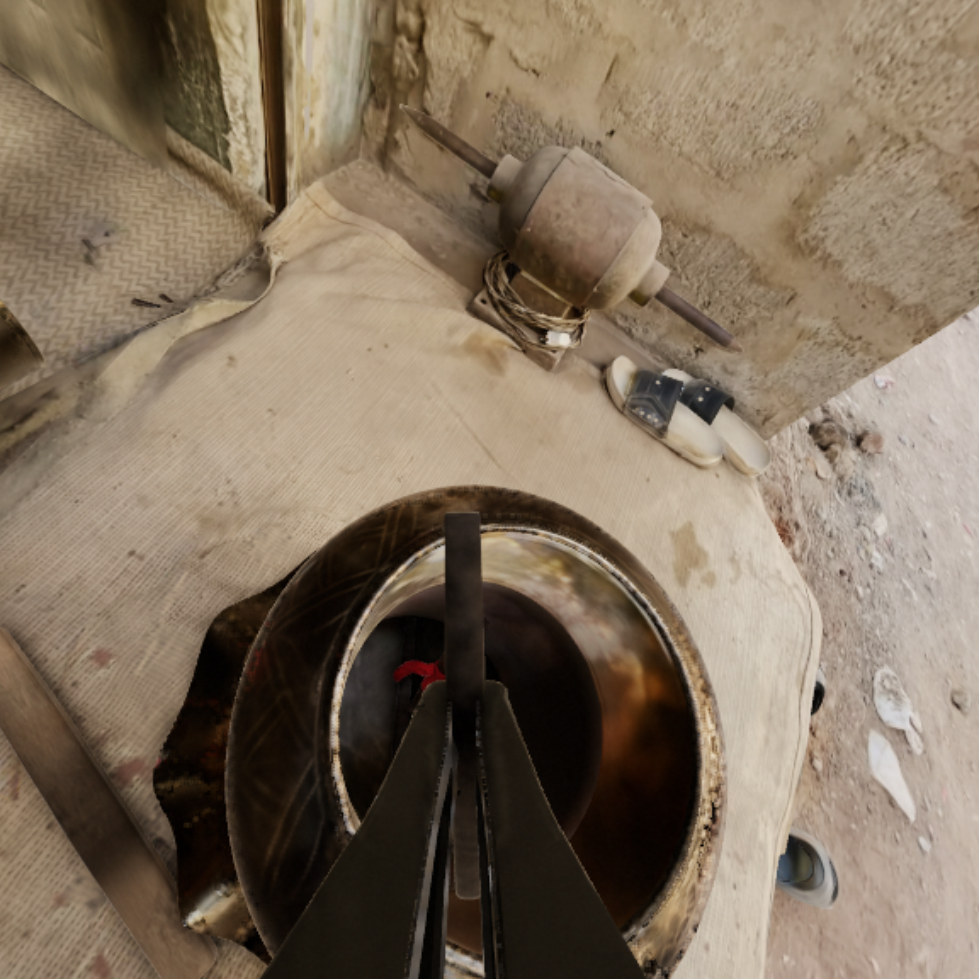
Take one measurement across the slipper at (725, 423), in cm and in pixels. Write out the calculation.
Physical size ≈ 21.4 cm
Edge pixels: (684, 372), (764, 470)
Size in the image = √((764 - 684)² + (470 - 372)²) = 127 px
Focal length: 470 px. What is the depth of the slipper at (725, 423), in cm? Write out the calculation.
Distance = focal length · physical size / size in the image = 470 · 21.4 / 127 = 79.2 cm
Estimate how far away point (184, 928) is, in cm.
33.6
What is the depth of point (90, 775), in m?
0.357
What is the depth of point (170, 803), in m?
0.366
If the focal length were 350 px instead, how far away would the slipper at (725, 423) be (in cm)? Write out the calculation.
Distance = focal length · physical size / size in the image = 350 · 21.4 / 127 = 59.0 cm
